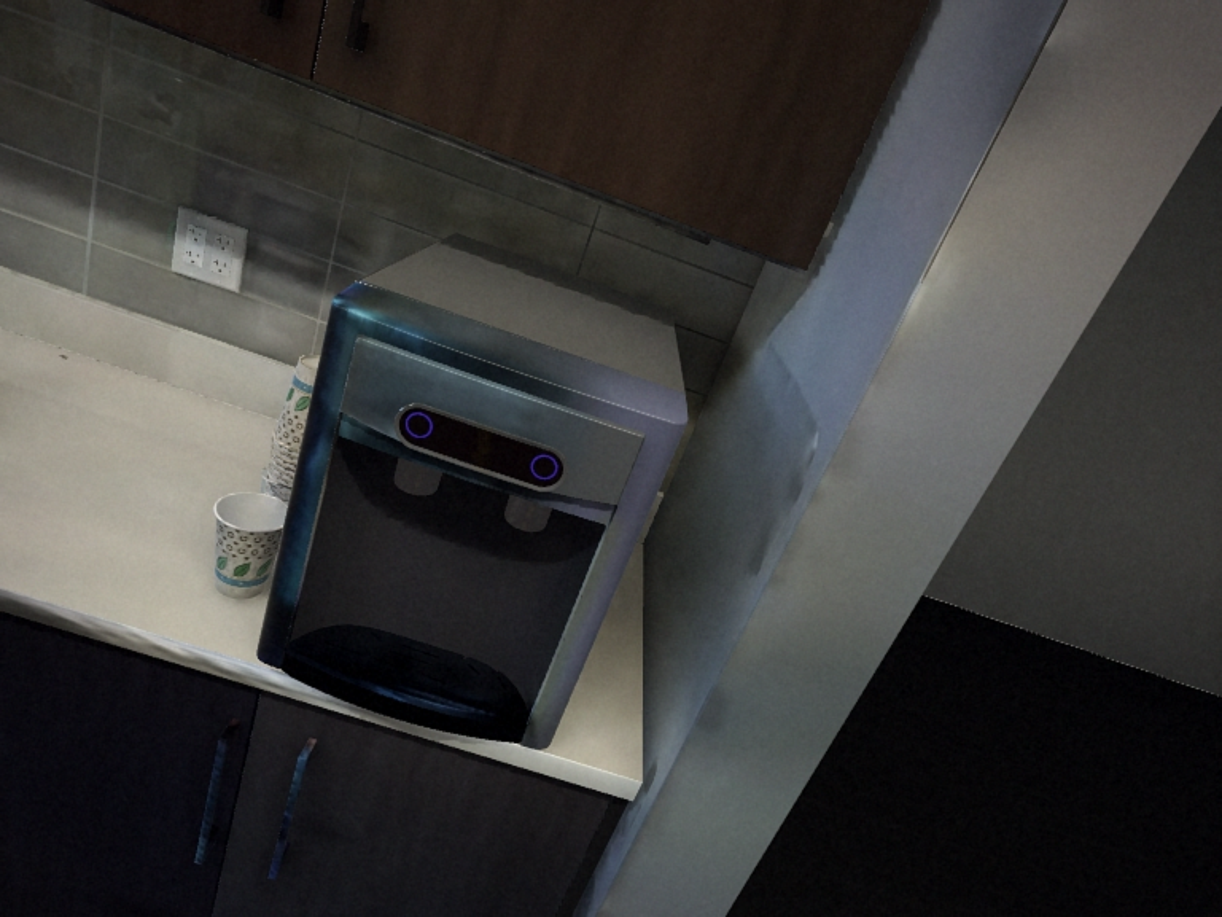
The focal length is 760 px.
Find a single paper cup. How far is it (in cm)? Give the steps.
Location: (260, 534)
Opposite edges: (250, 492), (250, 598)
Apparent span = 598 - 492 = 106 px
True span ≈ 13.4 cm
Distance = focal length * true span / apparent span = 760 * 13.4 / 106 = 96.1 cm
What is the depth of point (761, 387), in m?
1.03
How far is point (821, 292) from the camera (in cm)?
90.5
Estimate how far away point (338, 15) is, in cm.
85.0
